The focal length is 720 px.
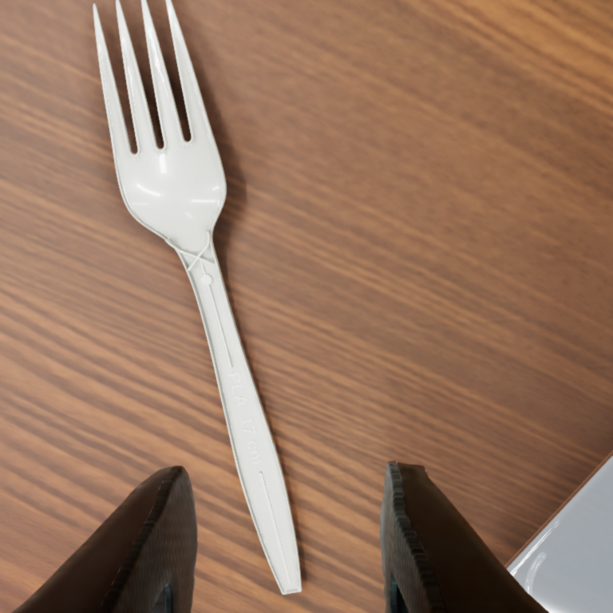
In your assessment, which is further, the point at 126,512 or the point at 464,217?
the point at 464,217

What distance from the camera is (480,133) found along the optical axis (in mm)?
187

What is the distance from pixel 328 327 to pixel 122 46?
92 mm

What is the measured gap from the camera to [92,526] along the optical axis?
226 millimetres

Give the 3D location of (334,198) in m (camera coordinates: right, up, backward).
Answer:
(0.008, 0.029, -0.193)

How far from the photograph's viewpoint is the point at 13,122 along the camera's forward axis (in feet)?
0.62

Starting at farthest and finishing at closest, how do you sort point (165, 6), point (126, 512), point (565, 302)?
point (565, 302), point (165, 6), point (126, 512)

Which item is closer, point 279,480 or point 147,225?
point 147,225

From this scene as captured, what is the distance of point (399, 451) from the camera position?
0.710ft

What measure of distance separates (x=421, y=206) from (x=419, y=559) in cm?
13.8

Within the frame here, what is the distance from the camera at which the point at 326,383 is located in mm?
210

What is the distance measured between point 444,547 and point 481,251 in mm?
137

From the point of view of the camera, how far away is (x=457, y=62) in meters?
0.18

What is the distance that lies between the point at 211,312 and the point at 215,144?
0.159 feet

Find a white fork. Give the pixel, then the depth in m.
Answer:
[183, 215], 0.183 m

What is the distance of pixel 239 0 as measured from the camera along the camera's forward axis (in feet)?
0.59

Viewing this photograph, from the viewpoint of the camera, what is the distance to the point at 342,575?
23.0 cm

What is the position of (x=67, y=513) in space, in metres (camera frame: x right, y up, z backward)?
(-0.075, -0.065, -0.225)
